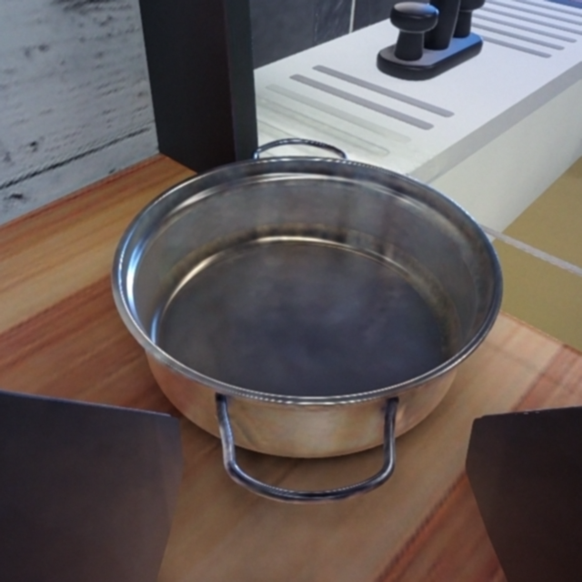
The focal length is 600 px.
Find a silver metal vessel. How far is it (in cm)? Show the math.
Location: (318, 335)
Edges: (146, 205), (437, 405)
Span in the image = sqrt((437 - 146)^2 + (405 - 205)^2) = 353 px
Physical span ≈ 9.4 cm
Depth = focal length * physical span / span in the image = 600 * 9.4 / 353 = 16.0 cm
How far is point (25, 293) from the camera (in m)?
0.180
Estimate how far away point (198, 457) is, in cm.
13.9
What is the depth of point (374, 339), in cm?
16.8
